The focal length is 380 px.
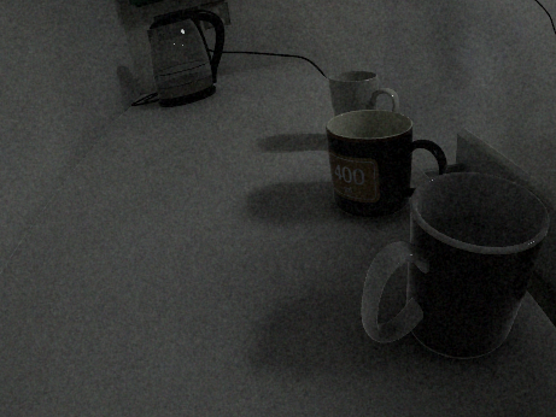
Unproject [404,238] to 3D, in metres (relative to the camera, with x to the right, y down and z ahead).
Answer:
(0.122, 0.028, 0.352)

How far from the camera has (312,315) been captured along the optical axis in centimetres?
28.9

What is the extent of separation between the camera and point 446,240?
18.6 centimetres

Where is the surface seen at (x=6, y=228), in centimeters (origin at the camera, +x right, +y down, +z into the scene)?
(-38.7, 2.2, 44.6)

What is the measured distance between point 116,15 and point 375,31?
2.780 feet

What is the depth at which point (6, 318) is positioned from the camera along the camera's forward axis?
334mm

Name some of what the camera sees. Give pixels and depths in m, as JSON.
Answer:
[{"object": "black mug", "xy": [366, 146], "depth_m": 0.345}, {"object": "clear glass kettle", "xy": [179, 76], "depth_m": 0.904}, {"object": "dark brown mug", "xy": [469, 222], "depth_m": 0.258}]

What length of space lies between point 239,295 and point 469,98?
136.9 centimetres

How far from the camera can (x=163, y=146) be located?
2.259 ft

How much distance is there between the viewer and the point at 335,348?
25.7 centimetres

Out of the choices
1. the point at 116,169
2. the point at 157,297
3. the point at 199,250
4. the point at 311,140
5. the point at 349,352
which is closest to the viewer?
the point at 349,352

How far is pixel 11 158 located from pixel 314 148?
0.47 m

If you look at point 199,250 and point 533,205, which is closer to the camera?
point 533,205

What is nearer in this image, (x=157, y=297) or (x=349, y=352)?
(x=349, y=352)

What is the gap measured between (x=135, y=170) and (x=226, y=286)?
14.33 inches

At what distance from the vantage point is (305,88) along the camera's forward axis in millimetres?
890

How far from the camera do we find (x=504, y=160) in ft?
1.95

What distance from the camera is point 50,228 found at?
0.49m
